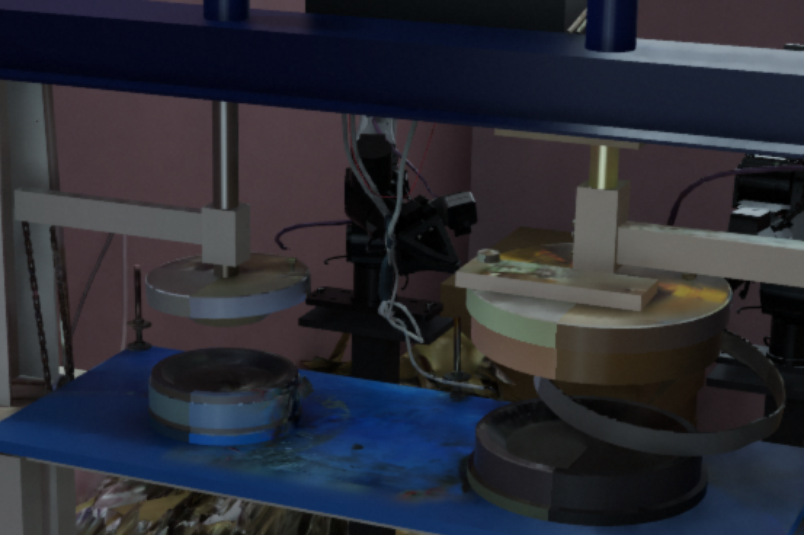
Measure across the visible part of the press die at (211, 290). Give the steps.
Physical size ≈ 21.2 cm
Endpoints: (145, 294), (310, 285)
Size in pixels = √((310 - 145)² + (294 - 285)²) = 165 px
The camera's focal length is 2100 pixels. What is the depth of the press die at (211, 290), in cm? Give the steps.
Distance = focal length · physical size / size in pixels = 2100 · 21.2 / 165 = 269.8 cm
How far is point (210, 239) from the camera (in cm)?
269.7
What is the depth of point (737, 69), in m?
2.297
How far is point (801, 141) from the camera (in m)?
2.285
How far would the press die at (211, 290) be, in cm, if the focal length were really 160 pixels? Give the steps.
Distance = focal length · physical size / size in pixels = 160 · 21.2 / 165 = 20.6 cm
